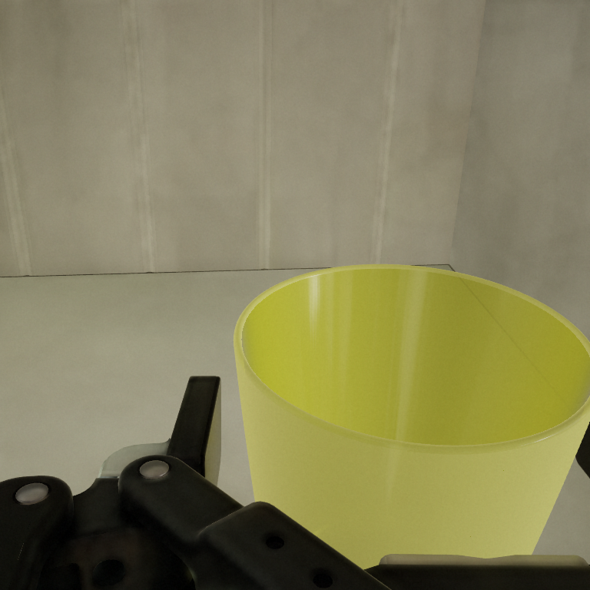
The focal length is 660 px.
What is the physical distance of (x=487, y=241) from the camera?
33.8 cm

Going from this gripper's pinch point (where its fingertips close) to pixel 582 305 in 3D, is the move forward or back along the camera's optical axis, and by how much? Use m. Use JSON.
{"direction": "forward", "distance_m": 0.083}

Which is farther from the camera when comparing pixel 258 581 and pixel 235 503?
pixel 235 503

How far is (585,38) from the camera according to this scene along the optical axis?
246 millimetres

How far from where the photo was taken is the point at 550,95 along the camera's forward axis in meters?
0.272

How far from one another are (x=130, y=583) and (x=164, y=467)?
0.019m

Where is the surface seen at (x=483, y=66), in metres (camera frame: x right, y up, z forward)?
(0.096, 0.116, 0.336)

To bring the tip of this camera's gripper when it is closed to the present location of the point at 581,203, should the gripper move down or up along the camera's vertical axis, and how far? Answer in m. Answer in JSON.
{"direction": "up", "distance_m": 0.059}

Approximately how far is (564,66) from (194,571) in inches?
9.58

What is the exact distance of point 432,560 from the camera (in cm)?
9.6

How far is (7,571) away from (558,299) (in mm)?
237

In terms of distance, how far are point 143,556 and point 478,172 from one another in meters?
0.288

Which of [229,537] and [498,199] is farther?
[498,199]

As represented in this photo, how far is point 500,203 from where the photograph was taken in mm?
322

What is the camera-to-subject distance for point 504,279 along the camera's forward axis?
1.051 feet

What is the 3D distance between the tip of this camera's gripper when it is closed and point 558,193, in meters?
0.144

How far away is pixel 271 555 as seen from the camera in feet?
0.278

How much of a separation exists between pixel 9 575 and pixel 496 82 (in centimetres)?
30.5

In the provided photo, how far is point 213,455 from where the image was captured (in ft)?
0.446

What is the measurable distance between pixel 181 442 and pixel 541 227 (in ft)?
0.694

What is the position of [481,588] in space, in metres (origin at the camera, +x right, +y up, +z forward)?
(0.025, -0.040, 0.090)

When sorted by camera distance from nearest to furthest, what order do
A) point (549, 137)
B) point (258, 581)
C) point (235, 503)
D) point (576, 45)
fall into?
point (258, 581) → point (235, 503) → point (576, 45) → point (549, 137)

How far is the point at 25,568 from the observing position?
88 millimetres

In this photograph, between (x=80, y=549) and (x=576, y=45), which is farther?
(x=576, y=45)

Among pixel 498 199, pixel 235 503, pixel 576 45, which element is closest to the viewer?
pixel 235 503

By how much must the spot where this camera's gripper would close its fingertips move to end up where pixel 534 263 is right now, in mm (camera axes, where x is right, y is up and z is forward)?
(80, 38, 120)

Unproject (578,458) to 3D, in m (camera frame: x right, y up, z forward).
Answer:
(0.068, -0.039, 0.159)
